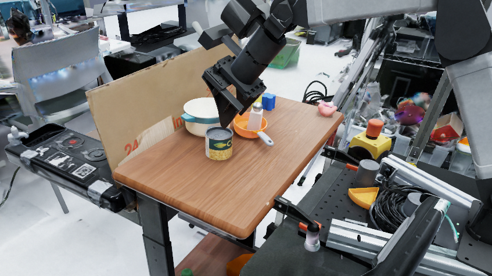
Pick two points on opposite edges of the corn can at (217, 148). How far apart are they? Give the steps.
True size: about 6.2 cm
Edges: (205, 148), (232, 148)
Apparent size = 232 - 205 = 27 px
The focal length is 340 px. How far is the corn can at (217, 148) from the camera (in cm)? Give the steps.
Depth = focal length * true size / apparent size = 340 * 6.2 / 27 = 78.1 cm
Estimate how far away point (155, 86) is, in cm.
86.2
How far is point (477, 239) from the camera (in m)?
0.603
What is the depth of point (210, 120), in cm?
85.1
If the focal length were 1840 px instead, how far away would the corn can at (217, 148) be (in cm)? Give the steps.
Depth = focal length * true size / apparent size = 1840 * 6.2 / 27 = 422.5 cm
